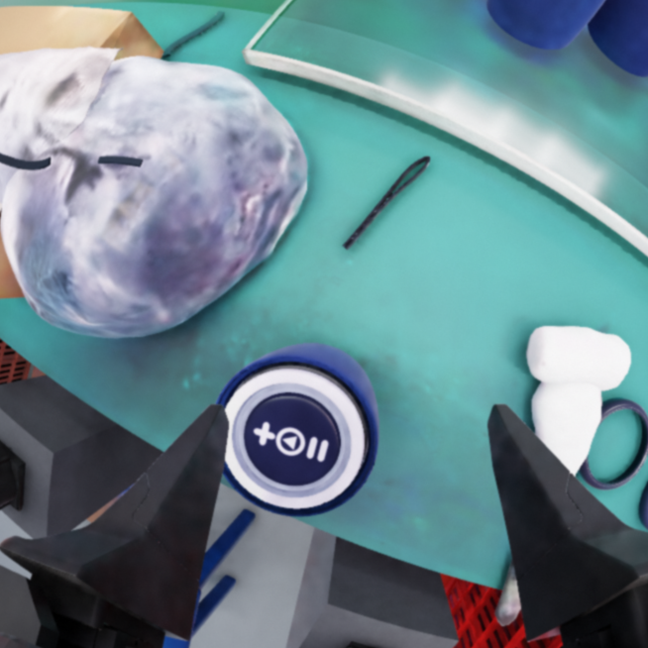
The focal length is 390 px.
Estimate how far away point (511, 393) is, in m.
0.276
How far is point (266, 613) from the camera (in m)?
0.944
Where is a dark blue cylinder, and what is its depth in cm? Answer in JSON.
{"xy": [297, 414], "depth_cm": 17.9}
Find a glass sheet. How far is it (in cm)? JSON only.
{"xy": [597, 150], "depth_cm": 23.3}
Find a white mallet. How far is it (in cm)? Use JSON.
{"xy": [553, 352], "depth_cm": 22.9}
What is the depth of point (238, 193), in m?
0.203
